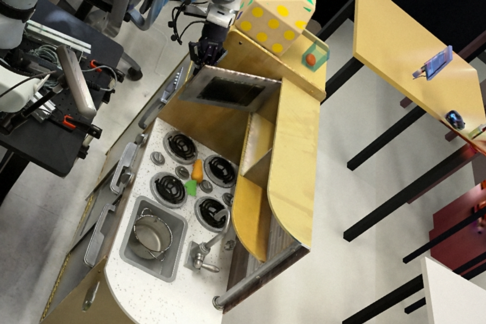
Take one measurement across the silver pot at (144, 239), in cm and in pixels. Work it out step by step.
Real size ≈ 13.6 cm
Edge pixels: (141, 257), (160, 218)
Size in the image = √((160 − 141)² + (257 − 218)²) = 43 px
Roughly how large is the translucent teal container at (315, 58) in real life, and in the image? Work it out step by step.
Real size ≈ 9.7 cm
Edge pixels: (305, 67), (325, 46)
Size in the image = √((325 − 305)² + (67 − 46)²) = 29 px
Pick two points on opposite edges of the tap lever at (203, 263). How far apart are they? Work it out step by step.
Real size ≈ 7.4 cm
Edge pixels: (194, 261), (217, 267)
Size in the image = √((217 − 194)² + (267 − 261)²) = 24 px
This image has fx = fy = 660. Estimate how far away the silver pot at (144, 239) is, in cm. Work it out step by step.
Distance from the camera = focal length × real size ÷ size in the image = 660 × 13.6 ÷ 43 = 208.7 cm
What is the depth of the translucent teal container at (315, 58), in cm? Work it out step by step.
Distance from the camera = focal length × real size ÷ size in the image = 660 × 9.7 ÷ 29 = 220.8 cm
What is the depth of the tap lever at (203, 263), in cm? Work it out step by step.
Distance from the camera = focal length × real size ÷ size in the image = 660 × 7.4 ÷ 24 = 203.5 cm
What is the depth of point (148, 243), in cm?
202.7
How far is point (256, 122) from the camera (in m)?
2.184
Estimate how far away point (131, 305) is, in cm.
178.7
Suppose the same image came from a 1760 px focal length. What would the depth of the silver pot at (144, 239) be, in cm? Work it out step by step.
Distance from the camera = focal length × real size ÷ size in the image = 1760 × 13.6 ÷ 43 = 556.7 cm
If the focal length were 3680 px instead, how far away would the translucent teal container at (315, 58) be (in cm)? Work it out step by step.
Distance from the camera = focal length × real size ÷ size in the image = 3680 × 9.7 ÷ 29 = 1230.9 cm
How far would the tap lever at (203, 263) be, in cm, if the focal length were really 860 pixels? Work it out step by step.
Distance from the camera = focal length × real size ÷ size in the image = 860 × 7.4 ÷ 24 = 265.2 cm
